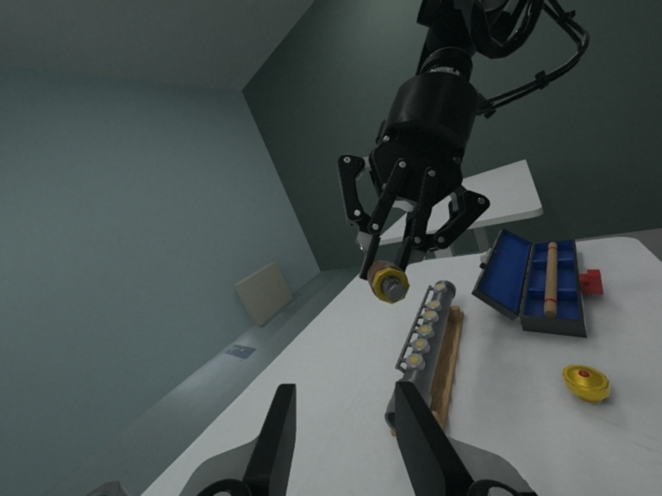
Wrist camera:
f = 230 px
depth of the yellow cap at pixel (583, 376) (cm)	22.4
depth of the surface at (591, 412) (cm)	21.9
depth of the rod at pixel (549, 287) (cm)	35.1
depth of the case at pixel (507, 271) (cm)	41.4
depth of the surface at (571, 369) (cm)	23.6
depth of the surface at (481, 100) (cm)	23.4
